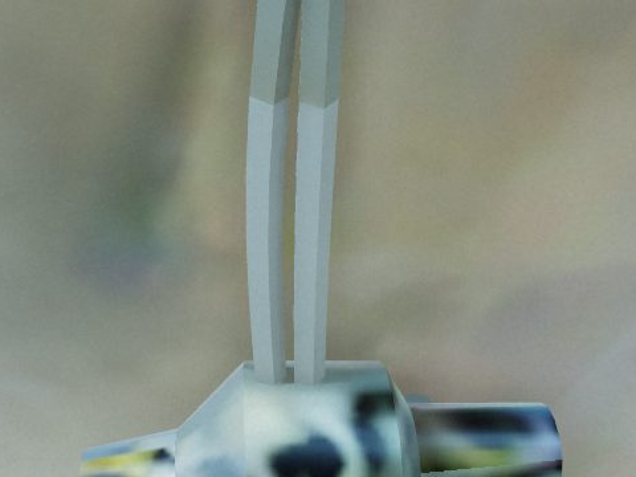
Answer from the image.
### I'm wondering how far point [109, 447] is from the thin grey cord at [312, 241]. Use cm. Just the number.
3.5

### Tell me the distance from the viewpoint to point [300, 239]. Use cm. Just the number.
7.9

### Estimate how far from the lens the thin grey cord at [312, 241] is. Use cm. Just the number.
7.8

### closer one? point [285, 89] / point [345, 371]
point [285, 89]

### Measure the straight-line distance from point [345, 371] to point [300, 239]. Use cm. Just the number.
2.1

### Report the point-to-point distance between point [492, 473] and point [350, 432]. Use cm. Just the number.
1.7

